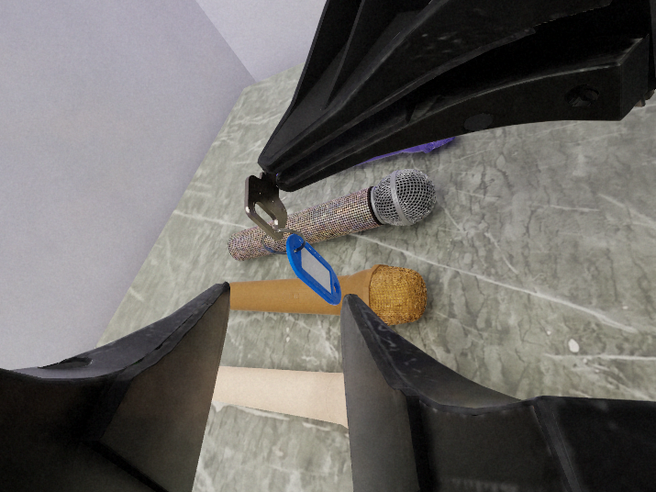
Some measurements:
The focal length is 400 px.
Question: Determine whether the gripper is lined up with the blue keyring tag to a tolerance of 4 cm. Answer yes or no.
Answer: Yes.

Question: What lateral correction lines the TCP up with the spot at pixel (x=489, y=234)? No need to be exact.
Answer: 15 cm to the right.

Question: Does aligning the hand with the metal keyring attachment located at (x=260, y=188) involve moving right? Answer yes or no.
Answer: No.

Question: Is the glittery microphone located at (x=394, y=205) sitting left or right of the fingertips?
Answer: Right.

Question: Under 5 cm from my fingertips to the spot at pixel (x=502, y=16)? Answer yes or no.
Answer: No.

Question: Guess how far the blue keyring tag is from the lens. No need to be exact.
Answer: 18 cm.

